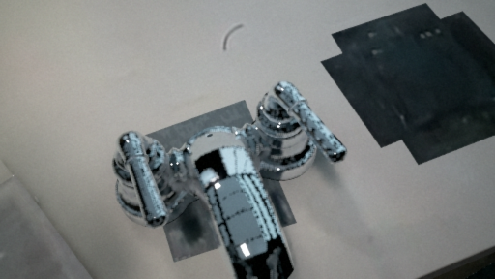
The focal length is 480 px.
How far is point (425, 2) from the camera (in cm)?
45.8
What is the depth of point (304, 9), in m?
0.463
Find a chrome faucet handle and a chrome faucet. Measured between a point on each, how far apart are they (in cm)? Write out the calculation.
Chrome faucet handle: at (143, 162), depth ~ 28.2 cm
Chrome faucet: at (221, 179), depth ~ 29.8 cm
Offset in the image plane ~ 4.7 cm
Depth offset = 29.8 - 28.2 = 1.6 cm
Total distance = sqrt(offset in the image plane**2 + depth offset**2) = sqrt(4.7**2 + 1.6**2) = 5.0 cm
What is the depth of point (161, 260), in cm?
33.8
